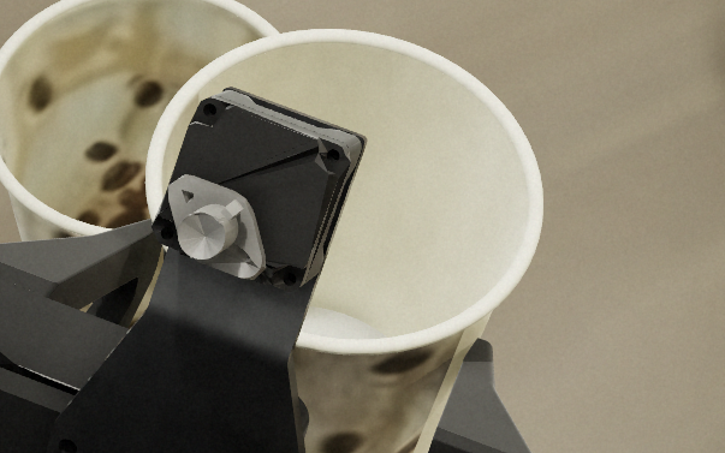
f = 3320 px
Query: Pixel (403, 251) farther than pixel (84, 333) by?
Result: My estimate is 12.2 centimetres.
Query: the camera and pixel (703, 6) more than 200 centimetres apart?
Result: No.
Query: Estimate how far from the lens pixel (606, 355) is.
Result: Looks like 85.5 centimetres.
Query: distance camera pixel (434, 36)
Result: Pixel (434, 36) sits about 91.7 centimetres away.
